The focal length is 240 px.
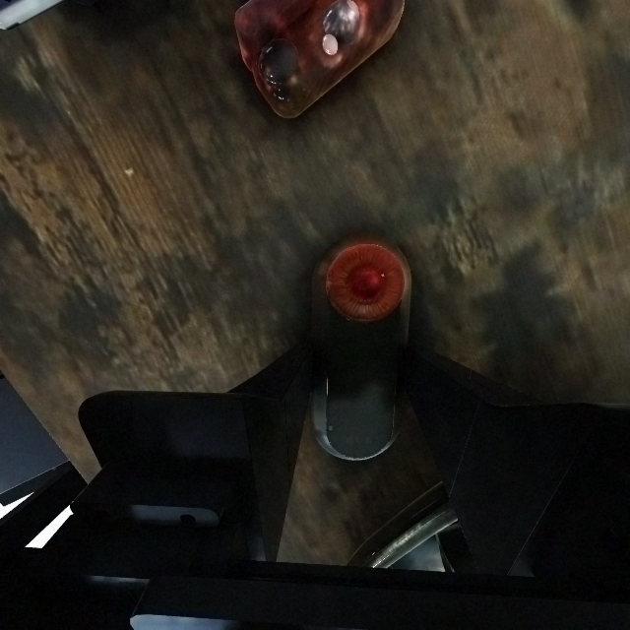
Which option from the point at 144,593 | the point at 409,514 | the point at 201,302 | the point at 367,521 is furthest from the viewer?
the point at 367,521

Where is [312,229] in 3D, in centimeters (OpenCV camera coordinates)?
(-0.1, -3.8, 10.8)

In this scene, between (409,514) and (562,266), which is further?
(562,266)

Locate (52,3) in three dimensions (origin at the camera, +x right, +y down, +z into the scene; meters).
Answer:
(-0.080, -0.096, 0.074)

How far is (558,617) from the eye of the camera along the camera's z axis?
0.082 ft

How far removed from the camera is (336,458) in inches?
4.98

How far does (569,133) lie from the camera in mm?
104

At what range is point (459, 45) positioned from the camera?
0.098 m

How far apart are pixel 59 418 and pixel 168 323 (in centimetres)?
7.6

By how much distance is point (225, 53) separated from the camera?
3.81 inches

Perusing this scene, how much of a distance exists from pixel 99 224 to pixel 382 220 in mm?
125

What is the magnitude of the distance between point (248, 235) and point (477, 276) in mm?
108

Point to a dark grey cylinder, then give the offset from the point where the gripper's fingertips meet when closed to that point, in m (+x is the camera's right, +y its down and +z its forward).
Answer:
(350, 364), offset (-0.003, 0.003, -0.020)

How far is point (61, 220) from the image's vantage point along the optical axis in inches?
4.15

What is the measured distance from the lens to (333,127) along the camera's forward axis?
102mm

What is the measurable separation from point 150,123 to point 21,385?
0.137m

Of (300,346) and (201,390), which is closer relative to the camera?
(300,346)

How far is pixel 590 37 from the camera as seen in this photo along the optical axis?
9.8 centimetres
